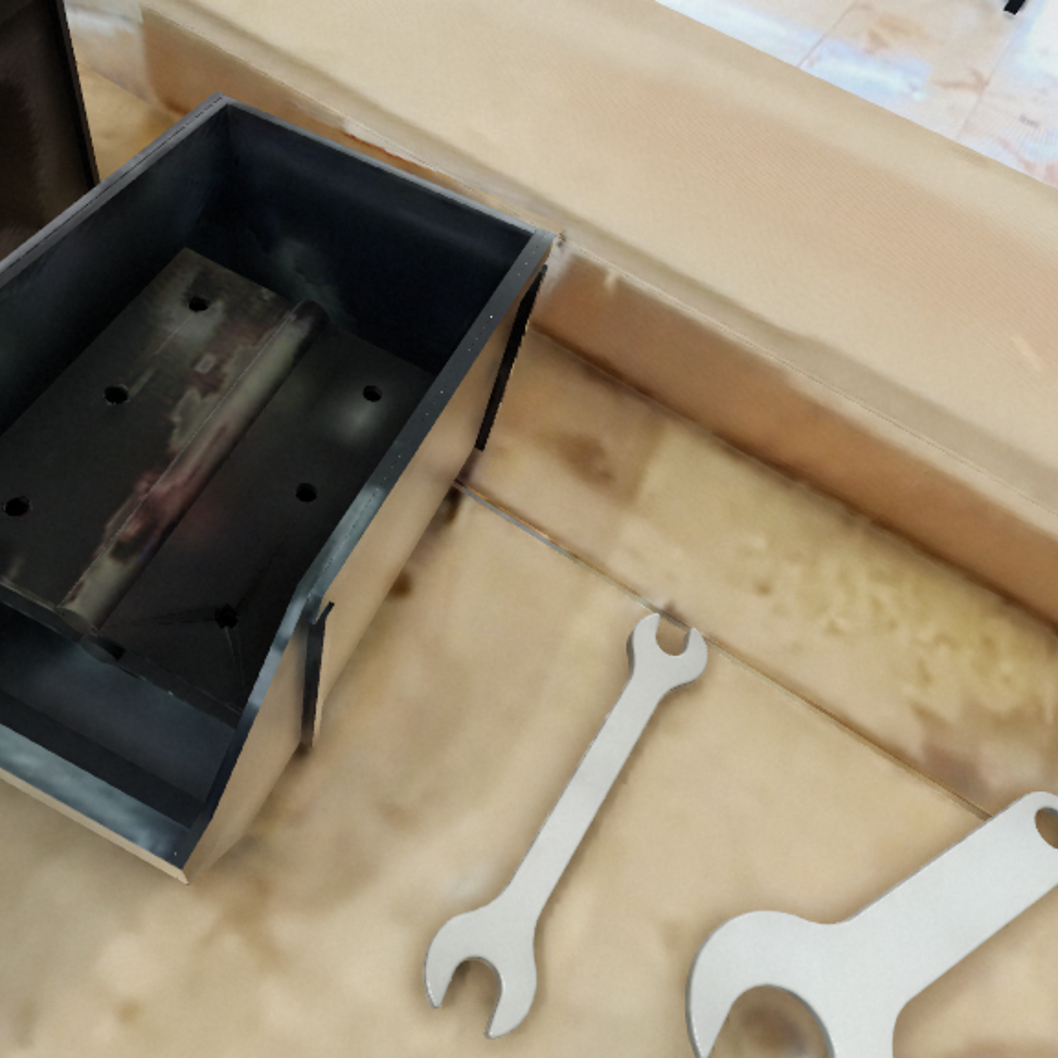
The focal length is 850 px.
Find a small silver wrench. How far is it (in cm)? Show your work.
Location: (607, 754)
Edges: (485, 964), (657, 630)
Size in pixels = sqrt((657 - 485)**2 + (964 - 630)**2) = 376 px
Real size ~ 8.9 cm
Depth = focal length * real size / size in pixels = 850 * 8.9 / 376 = 20.1 cm
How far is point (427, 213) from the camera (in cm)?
19.7
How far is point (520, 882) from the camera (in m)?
0.18
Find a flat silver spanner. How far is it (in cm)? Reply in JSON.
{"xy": [853, 1012], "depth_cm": 17.6}
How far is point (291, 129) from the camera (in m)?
0.20
